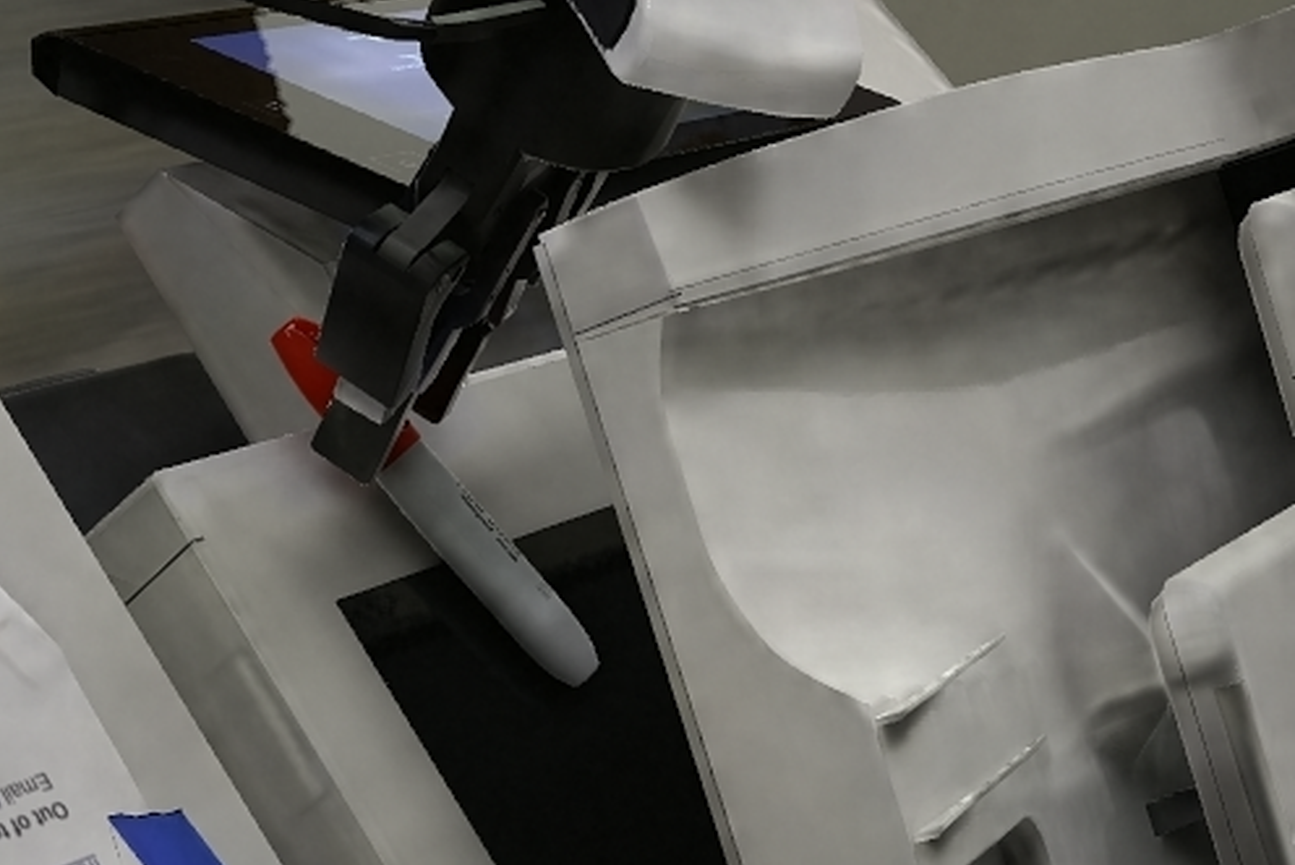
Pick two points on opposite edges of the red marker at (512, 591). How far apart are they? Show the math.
Physical size ≈ 8.6 cm
Endpoints: (397, 457), (587, 678)
Size in the image = √((587 − 397)² + (678 − 457)²) = 291 px
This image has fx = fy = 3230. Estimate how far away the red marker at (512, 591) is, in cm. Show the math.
Distance from the camera = focal length × physical size / size in the image = 3230 × 8.6 / 291 = 95.5 cm
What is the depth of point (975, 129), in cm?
90.4
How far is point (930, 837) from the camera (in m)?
0.780
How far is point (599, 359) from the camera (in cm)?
80.5
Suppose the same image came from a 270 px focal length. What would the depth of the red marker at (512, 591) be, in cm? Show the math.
Distance from the camera = focal length × physical size / size in the image = 270 × 8.6 / 291 = 8.0 cm
